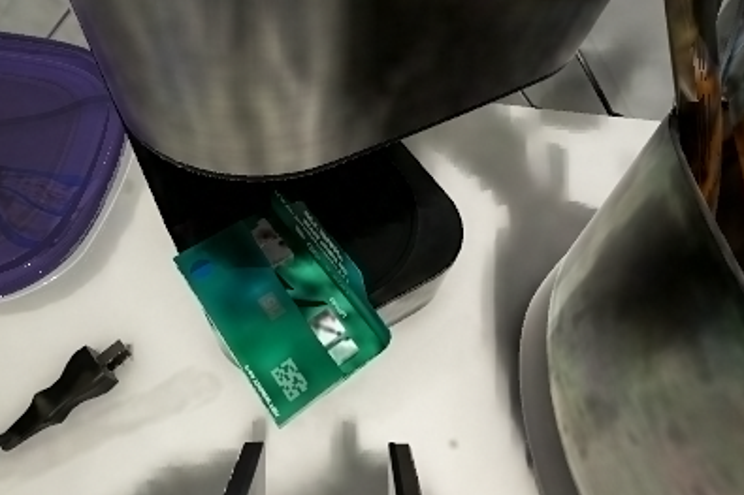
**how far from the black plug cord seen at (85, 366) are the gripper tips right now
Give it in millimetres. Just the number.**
147

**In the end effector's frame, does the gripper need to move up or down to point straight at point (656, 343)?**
up

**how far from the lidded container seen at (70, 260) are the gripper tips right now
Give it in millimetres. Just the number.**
168

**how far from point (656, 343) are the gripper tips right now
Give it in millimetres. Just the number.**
104

